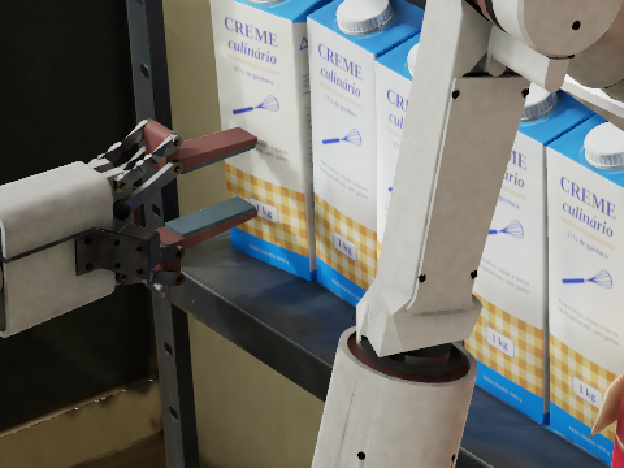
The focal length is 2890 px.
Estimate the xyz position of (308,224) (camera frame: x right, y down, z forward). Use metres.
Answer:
(-0.002, -0.006, 1.864)

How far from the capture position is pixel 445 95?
1.022 metres

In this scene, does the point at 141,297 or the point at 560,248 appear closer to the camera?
the point at 560,248

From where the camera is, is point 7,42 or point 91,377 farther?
point 91,377

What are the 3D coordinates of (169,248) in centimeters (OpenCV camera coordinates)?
(-9.0, 0.9, 182.5)

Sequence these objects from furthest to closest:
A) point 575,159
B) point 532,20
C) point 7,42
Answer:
point 7,42
point 575,159
point 532,20

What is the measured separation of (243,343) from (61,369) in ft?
2.376

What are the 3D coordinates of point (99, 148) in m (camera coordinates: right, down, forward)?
(-0.183, -0.073, 2.498)

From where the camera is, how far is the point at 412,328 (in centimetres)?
105.7

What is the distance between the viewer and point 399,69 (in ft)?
5.648

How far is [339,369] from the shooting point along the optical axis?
3.519 ft

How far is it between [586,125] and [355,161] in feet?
0.677

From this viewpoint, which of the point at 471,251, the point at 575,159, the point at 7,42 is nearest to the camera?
the point at 471,251

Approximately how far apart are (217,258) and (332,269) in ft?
0.311

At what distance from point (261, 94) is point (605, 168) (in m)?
0.317

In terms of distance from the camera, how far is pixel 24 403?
8.358 ft

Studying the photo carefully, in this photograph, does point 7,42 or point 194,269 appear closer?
point 194,269

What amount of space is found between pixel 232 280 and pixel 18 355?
2.204 ft

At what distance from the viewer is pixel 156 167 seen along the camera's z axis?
1.811 metres

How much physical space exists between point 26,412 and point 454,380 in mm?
1516

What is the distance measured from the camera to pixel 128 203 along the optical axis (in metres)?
1.787

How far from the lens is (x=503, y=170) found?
104.9 cm

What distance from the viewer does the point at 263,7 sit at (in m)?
1.812
